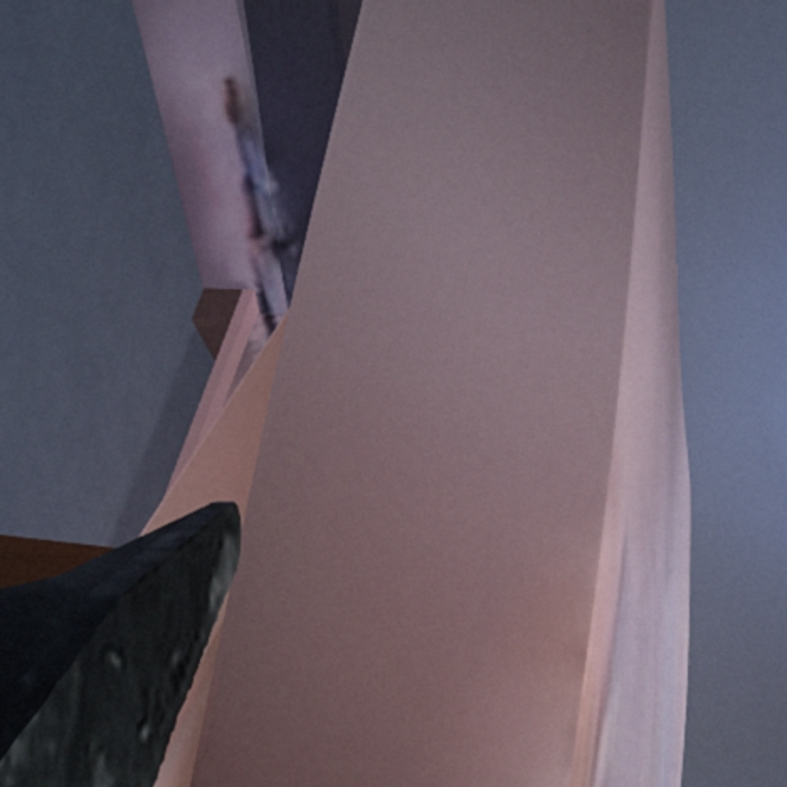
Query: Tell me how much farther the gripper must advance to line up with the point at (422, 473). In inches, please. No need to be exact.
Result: 1 inch.
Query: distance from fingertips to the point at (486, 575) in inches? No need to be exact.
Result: 1 inch.
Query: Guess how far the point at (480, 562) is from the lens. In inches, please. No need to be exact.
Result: 6 inches.
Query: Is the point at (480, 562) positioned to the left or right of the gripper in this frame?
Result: Left.
